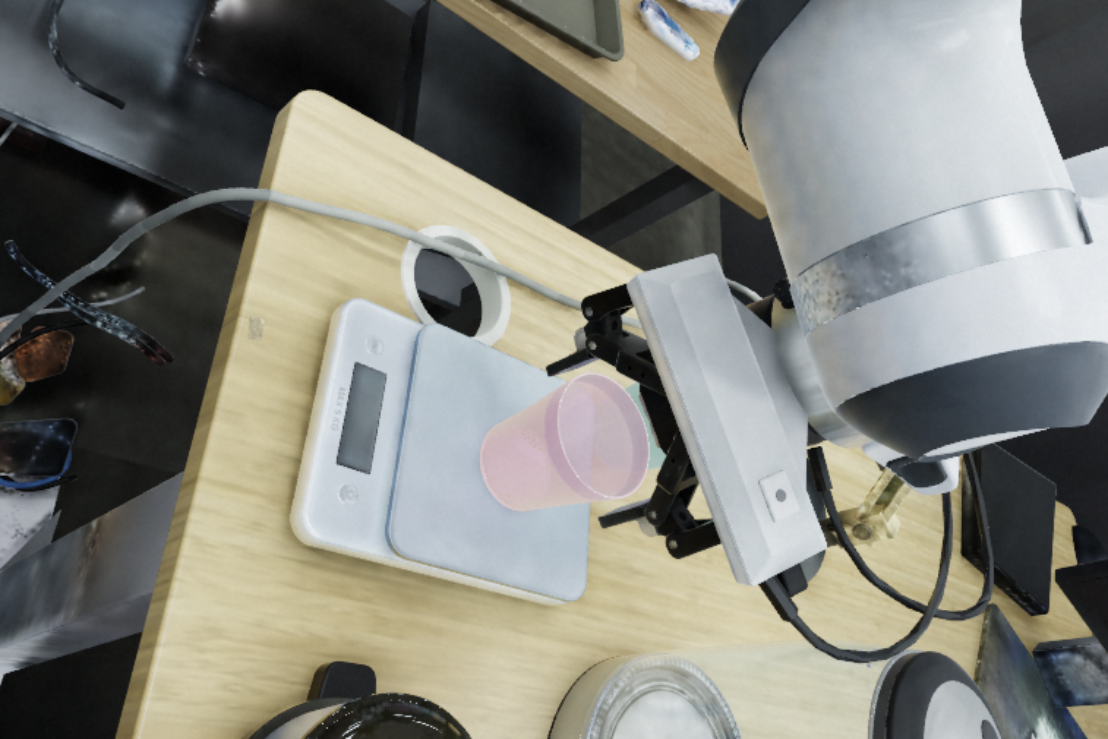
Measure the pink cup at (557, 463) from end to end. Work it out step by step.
Physical size: about 10.3 cm
Endpoints: (496, 500), (641, 413)
Apparent size = sqrt((641 - 496)^2 + (500 - 413)^2) = 169 px
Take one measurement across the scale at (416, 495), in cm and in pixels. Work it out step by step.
Physical size: about 15.2 cm
Endpoints: (427, 575), (485, 344)
Apparent size = sqrt((485 - 427)^2 + (575 - 344)^2) = 238 px
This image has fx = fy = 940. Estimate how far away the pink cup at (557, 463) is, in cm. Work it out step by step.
Distance from the camera = focal length * physical size / apparent size = 940 * 10.3 / 169 = 57.3 cm
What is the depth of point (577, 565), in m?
0.610
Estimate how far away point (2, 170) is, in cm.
124.2
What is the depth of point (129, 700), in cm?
44.2
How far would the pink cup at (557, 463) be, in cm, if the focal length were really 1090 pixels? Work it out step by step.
Distance from the camera = focal length * physical size / apparent size = 1090 * 10.3 / 169 = 66.4 cm
